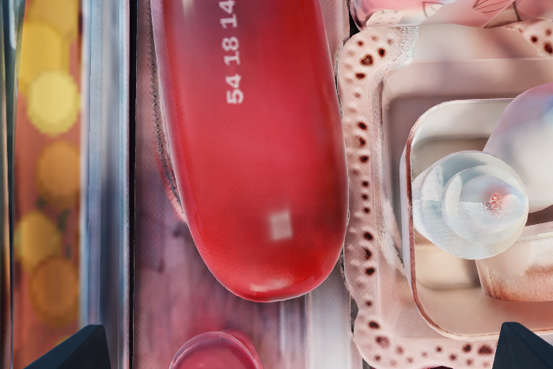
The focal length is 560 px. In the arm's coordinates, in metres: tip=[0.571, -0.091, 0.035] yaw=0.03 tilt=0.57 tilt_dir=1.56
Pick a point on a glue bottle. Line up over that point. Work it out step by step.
Glue bottle: pixel (441, 210)
Spot straight below the gripper: (293, 288)
Error right in the picture ~ 0.045 m
Error up in the picture ~ 0.030 m
Picture right, in the arm's axes = (cos(yaw), sin(yaw)) = (cos(0.03), sin(0.03)) = (1.000, 0.030)
Picture up, in the arm's axes = (-sin(yaw), cos(yaw)) = (-0.030, 1.000)
Move = error right * picture right + error up * picture up = 0.045 * (1.000, 0.030) + 0.030 * (-0.030, 1.000) = (0.044, 0.031) m
Goal = tip + move = (0.571, -0.091) + (0.044, 0.031) = (0.615, -0.060) m
Length of the move = sqrt(0.044**2 + 0.031**2) = 0.054 m
Lined up already (within 0.02 m)? 0.054 >= 0.02, so no
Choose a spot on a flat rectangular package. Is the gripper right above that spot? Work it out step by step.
Flat rectangular package: pixel (64, 267)
Spot straight below the gripper: (293, 288)
Error right in the picture ~ -0.079 m
Error up in the picture ~ 0.007 m
Picture right, in the arm's axes = (cos(yaw), sin(yaw)) = (cos(0.03), sin(0.03)) = (1.000, 0.030)
Picture up, in the arm's axes = (-sin(yaw), cos(yaw)) = (-0.030, 1.000)
Move = error right * picture right + error up * picture up = -0.079 * (1.000, 0.030) + 0.007 * (-0.030, 1.000) = (-0.079, 0.005) m
Goal = tip + move = (0.571, -0.091) + (-0.079, 0.005) = (0.492, -0.086) m
Length of the move = sqrt((-0.079)**2 + 0.005**2) = 0.079 m
Lined up (within 0.02 m)? 0.079 >= 0.02, so no
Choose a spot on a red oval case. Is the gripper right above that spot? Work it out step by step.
Red oval case: pixel (263, 9)
Spot straight below the gripper: (293, 288)
Error right in the picture ~ -0.014 m
Error up in the picture ~ 0.103 m
Picture right, in the arm's axes = (cos(yaw), sin(yaw)) = (cos(0.03), sin(0.03)) = (1.000, 0.030)
Picture up, in the arm's axes = (-sin(yaw), cos(yaw)) = (-0.030, 1.000)
Move = error right * picture right + error up * picture up = -0.014 * (1.000, 0.030) + 0.103 * (-0.030, 1.000) = (-0.017, 0.103) m
Goal = tip + move = (0.571, -0.091) + (-0.017, 0.103) = (0.554, 0.012) m
Length of the move = sqrt((-0.017)**2 + 0.103**2) = 0.104 m
Lined up (within 0.02 m)? 0.104 >= 0.02, so no
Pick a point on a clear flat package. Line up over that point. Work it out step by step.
Clear flat package: pixel (117, 28)
Spot straight below the gripper: (293, 288)
Error right in the picture ~ -0.070 m
Error up in the picture ~ 0.096 m
Picture right, in the arm's axes = (cos(yaw), sin(yaw)) = (cos(0.03), sin(0.03)) = (1.000, 0.030)
Picture up, in the arm's axes = (-sin(yaw), cos(yaw)) = (-0.030, 1.000)
Move = error right * picture right + error up * picture up = -0.070 * (1.000, 0.030) + 0.096 * (-0.030, 1.000) = (-0.073, 0.094) m
Goal = tip + move = (0.571, -0.091) + (-0.073, 0.094) = (0.498, 0.003) m
Length of the move = sqrt((-0.073)**2 + 0.094**2) = 0.119 m
Lined up already (within 0.02 m)? 0.119 >= 0.02, so no
